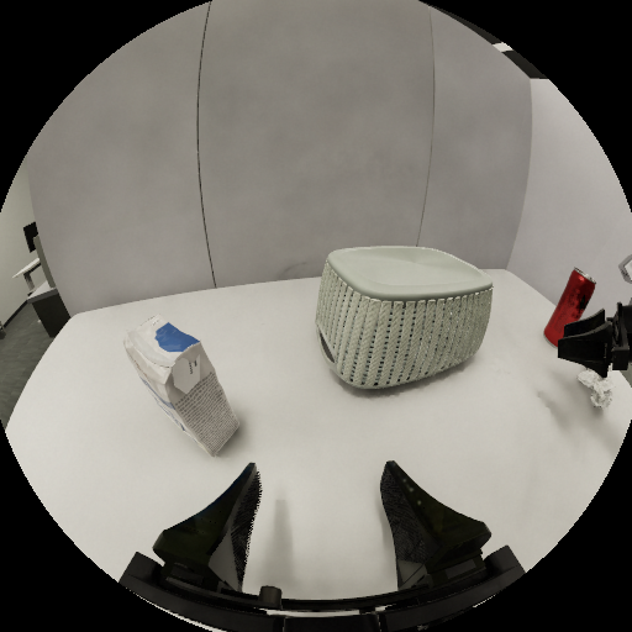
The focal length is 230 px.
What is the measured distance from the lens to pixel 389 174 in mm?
335

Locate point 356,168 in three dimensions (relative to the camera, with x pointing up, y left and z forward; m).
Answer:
(0.244, -0.066, 0.320)

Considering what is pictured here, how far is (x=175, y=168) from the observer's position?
0.25 m

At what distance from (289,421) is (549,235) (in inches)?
29.64

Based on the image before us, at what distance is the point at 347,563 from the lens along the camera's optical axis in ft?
0.30

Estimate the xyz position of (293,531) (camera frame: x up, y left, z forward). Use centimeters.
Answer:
(-15.6, 1.7, 11.3)

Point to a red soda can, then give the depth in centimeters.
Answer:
(570,311), 21.2 centimeters

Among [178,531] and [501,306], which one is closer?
[178,531]

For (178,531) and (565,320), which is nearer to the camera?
(178,531)

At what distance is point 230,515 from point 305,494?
3.97 inches

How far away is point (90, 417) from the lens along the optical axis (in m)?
0.16

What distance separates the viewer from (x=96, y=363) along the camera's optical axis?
0.22m

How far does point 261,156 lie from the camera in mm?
280

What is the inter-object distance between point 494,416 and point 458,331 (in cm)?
11.2

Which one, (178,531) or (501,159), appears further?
(501,159)

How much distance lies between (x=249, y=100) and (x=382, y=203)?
284 mm

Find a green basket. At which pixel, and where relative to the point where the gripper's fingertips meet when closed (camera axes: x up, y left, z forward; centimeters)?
(388,273), offset (12.8, -6.3, 9.5)

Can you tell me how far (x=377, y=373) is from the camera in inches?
7.68

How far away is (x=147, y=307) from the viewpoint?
13.37 inches
